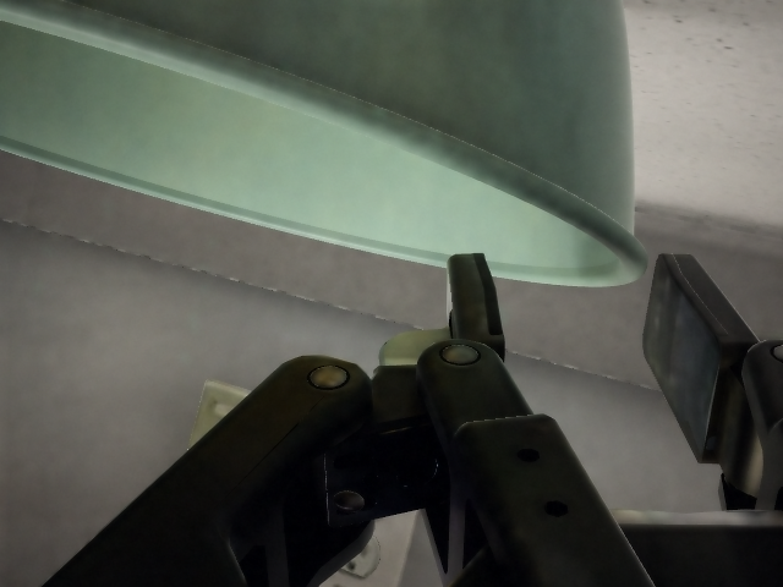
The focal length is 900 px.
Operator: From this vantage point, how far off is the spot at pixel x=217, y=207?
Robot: 241 mm
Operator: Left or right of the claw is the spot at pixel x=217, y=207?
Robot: left
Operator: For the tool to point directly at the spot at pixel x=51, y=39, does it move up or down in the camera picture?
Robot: up
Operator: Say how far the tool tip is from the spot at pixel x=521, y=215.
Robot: 34 mm
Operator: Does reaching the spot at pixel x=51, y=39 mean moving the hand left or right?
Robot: left
